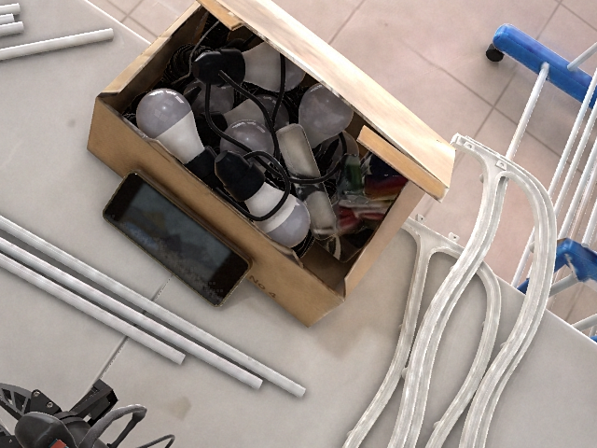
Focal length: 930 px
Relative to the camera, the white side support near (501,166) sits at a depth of 118 centimeters.
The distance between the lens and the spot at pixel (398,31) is 214 centimeters.
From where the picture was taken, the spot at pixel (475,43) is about 219 centimeters away.
